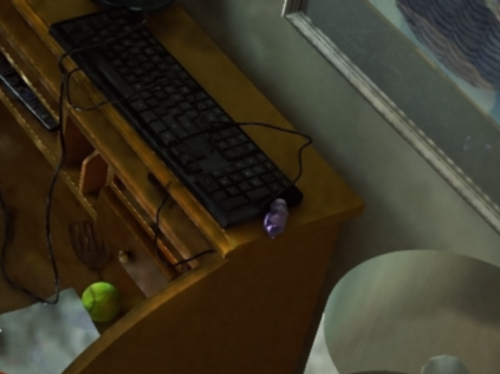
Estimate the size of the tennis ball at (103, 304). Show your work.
True span ≈ 6.1 cm
Endpoints: (93, 284), (111, 318)
Span in the image = sqrt((111 - 93)^2 + (318 - 284)^2) = 38 px
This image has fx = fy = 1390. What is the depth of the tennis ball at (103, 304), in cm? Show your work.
Depth = focal length * true span / span in the image = 1390 * 6.1 / 38 = 223.1 cm
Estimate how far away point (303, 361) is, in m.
2.232
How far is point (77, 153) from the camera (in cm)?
221.9
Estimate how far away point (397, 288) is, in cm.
172.2
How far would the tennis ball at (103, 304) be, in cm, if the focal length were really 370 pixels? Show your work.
Depth = focal length * true span / span in the image = 370 * 6.1 / 38 = 59.4 cm
